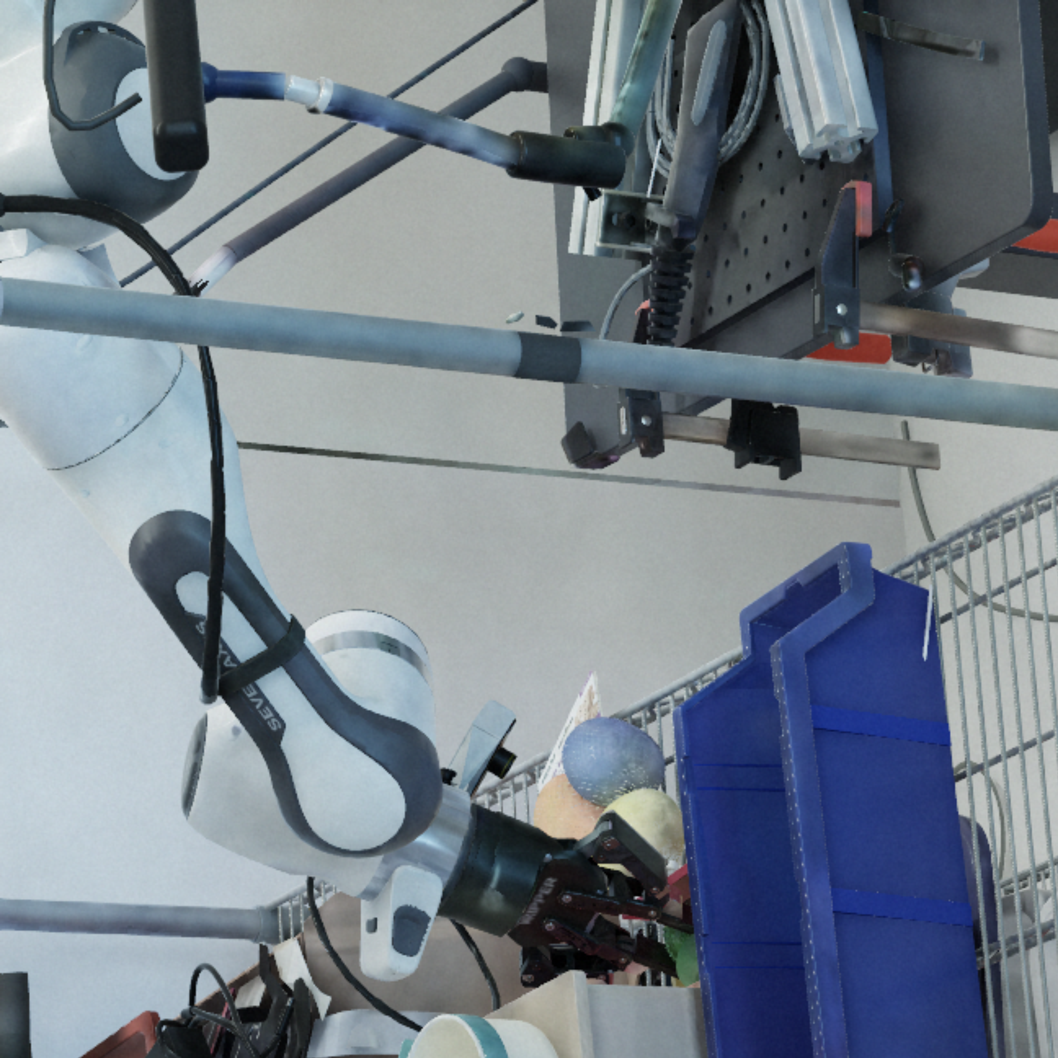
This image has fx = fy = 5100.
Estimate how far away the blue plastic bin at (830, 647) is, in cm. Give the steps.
Real size ≈ 17.5 cm
Opposite edges: (685, 856), (959, 824)
Size in pixels = √((959 − 685)² + (856 − 824)²) = 276 px
Depth = focal length × real size / size in pixels = 5100 × 17.5 / 276 = 323.4 cm
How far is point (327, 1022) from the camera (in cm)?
350.4
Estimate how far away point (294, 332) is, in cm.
270.6
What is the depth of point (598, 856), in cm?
325.1
